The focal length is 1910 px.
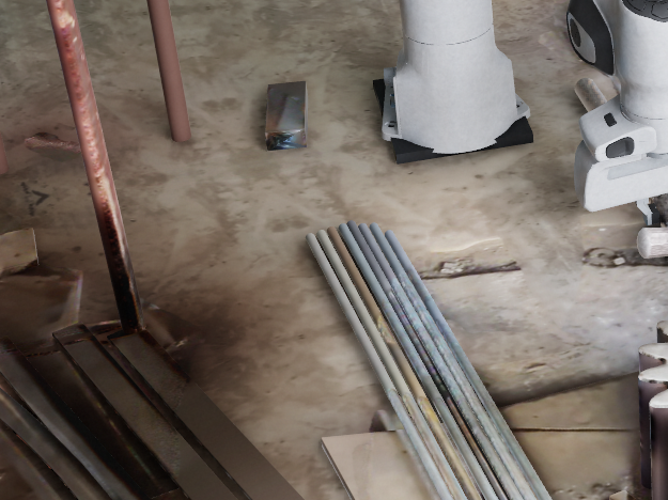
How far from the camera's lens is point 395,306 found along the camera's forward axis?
2.041 meters

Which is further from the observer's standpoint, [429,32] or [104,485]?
[429,32]

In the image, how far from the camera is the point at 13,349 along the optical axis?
82.25 inches

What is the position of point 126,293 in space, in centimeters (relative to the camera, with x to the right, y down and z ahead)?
(-22.3, 4.7, 205.8)

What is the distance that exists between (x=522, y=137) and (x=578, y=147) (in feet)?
0.872

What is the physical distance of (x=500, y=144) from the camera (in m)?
2.337

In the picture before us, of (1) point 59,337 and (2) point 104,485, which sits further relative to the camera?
(1) point 59,337

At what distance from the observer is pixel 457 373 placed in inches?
75.92

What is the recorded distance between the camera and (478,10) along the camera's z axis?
225.4cm

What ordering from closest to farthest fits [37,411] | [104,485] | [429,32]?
[104,485], [37,411], [429,32]

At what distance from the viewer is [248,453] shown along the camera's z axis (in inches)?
73.82

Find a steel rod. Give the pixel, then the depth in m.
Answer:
[364,247], 2.146 m

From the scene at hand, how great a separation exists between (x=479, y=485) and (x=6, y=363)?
576 millimetres

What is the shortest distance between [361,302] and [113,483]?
0.353 m

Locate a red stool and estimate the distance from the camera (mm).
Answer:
(104, 207), 1997 mm

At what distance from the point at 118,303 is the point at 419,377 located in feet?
1.162

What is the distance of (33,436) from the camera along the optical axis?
6.396 ft

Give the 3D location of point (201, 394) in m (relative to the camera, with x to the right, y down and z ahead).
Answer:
(-0.137, 0.149, 1.971)

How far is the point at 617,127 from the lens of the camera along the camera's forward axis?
202.2 cm
